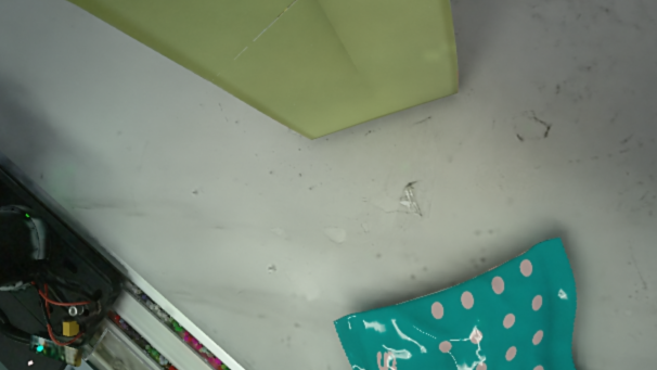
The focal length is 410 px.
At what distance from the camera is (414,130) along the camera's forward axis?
288 millimetres

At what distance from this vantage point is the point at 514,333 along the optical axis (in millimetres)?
236

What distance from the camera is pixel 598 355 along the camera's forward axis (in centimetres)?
24.8

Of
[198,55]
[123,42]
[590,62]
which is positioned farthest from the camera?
[123,42]

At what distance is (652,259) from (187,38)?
0.28m

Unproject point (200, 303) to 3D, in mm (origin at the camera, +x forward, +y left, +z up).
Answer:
(339, 98, -92)

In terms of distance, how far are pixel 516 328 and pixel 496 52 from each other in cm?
18.0

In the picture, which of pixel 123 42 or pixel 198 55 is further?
pixel 123 42

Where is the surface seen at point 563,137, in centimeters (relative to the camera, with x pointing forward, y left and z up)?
(25.6, -15.6, 3.2)

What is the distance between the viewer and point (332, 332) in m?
0.30

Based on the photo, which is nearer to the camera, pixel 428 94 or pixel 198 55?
pixel 198 55

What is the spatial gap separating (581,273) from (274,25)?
0.24m

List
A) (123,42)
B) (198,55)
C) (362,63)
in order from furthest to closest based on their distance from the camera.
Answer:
(123,42)
(362,63)
(198,55)

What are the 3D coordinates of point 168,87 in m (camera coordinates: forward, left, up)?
(0.353, 0.130, 0.082)

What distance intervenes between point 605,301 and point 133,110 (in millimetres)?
383

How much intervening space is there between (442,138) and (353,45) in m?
0.11

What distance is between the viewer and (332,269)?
0.30m

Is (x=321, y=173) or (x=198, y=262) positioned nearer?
(x=321, y=173)

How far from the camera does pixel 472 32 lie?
0.28 metres

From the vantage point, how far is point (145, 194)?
0.36 m

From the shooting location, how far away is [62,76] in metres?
0.39

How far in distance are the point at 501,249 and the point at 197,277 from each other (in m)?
0.23

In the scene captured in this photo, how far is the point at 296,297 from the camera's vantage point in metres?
0.31
